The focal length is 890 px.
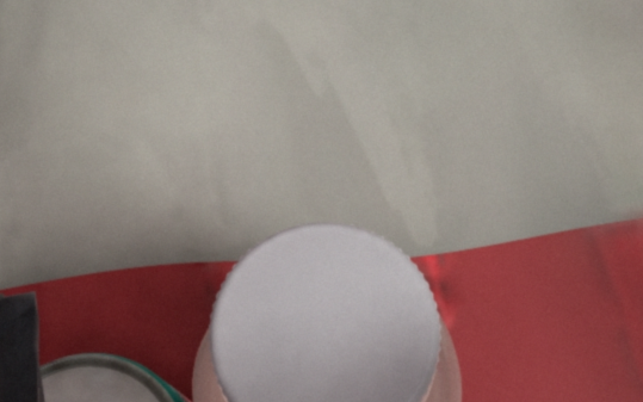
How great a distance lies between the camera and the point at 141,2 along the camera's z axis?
40.6 cm

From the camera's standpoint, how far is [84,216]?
0.37m

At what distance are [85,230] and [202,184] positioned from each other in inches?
2.05

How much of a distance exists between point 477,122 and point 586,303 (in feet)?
0.29

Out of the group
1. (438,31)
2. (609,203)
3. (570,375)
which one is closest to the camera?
(570,375)

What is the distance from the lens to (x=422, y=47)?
39.8 centimetres

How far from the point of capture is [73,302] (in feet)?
1.19

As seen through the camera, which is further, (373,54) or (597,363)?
(373,54)

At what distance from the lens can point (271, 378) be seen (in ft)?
0.49

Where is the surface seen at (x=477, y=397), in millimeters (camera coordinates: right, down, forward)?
(61, 77, 347)

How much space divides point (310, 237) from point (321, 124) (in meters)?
0.23

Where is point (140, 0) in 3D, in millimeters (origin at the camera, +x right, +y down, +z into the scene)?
(-82, -91, 407)

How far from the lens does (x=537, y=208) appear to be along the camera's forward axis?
373 mm

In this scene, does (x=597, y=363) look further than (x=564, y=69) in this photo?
No

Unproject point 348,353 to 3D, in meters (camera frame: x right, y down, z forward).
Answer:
(0.005, 0.026, 0.152)

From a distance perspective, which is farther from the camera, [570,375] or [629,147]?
[629,147]

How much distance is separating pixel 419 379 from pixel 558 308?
0.22m

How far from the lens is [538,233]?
37.0 cm

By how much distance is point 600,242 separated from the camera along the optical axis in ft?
1.21

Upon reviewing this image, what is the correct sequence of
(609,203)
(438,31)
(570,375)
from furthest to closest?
(438,31), (609,203), (570,375)

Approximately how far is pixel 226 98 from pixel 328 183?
0.06 m

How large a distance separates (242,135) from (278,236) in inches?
9.10

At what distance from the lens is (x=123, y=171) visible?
38.1cm
